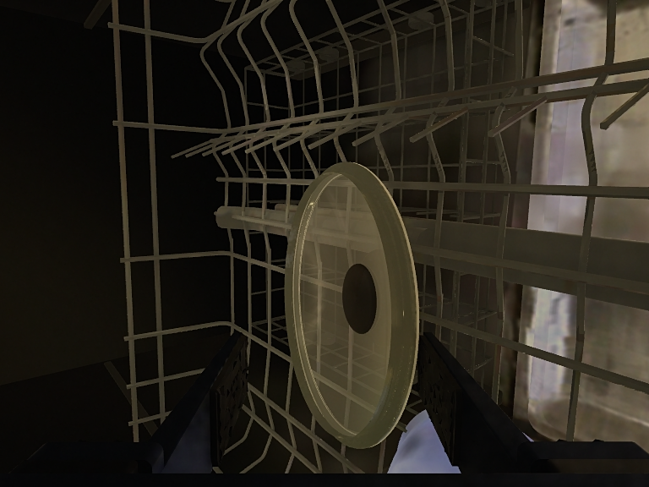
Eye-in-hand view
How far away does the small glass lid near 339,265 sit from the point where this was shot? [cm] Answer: Roughly 27.0 cm from the viewpoint.
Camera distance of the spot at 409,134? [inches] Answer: It's about 26.9 in away.
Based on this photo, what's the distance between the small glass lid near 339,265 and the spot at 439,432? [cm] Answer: Straight line: 13.9 cm.
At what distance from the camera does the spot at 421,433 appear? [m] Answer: Its depth is about 0.229 m.
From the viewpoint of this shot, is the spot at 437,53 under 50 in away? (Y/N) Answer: Y.
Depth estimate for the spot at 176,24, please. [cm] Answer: It's roughly 64.3 cm from the lens.
